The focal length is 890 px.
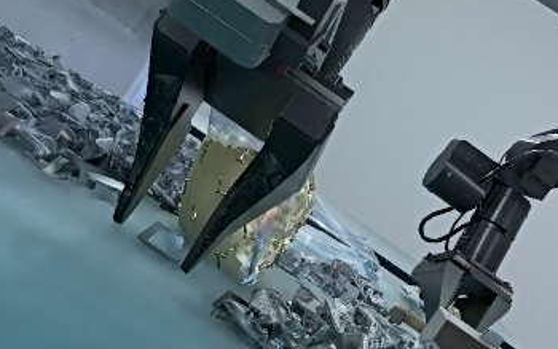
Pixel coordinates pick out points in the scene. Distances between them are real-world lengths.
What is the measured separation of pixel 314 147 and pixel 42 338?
0.167 m

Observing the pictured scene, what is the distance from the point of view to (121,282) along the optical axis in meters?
0.357

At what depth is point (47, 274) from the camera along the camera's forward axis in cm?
30.5

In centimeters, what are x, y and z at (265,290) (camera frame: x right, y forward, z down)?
(-0.6, 40.2, 5.3)

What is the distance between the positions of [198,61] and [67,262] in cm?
11.7

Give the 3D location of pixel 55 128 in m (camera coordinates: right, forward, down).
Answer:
(-0.142, 0.578, -0.029)

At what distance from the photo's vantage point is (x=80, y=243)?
1.234 feet

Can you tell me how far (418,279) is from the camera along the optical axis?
1.030 meters

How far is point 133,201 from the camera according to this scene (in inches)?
17.66

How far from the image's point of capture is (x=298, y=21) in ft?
1.106

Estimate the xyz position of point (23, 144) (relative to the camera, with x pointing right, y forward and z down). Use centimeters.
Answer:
(-14.3, 50.6, -1.6)

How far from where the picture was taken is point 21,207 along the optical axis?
1.212 ft

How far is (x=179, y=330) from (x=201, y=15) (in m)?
0.120

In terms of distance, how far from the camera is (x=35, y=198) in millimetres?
402

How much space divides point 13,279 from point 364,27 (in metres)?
0.224

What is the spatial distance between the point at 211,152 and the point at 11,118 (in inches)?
4.69

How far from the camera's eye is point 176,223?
0.585 m
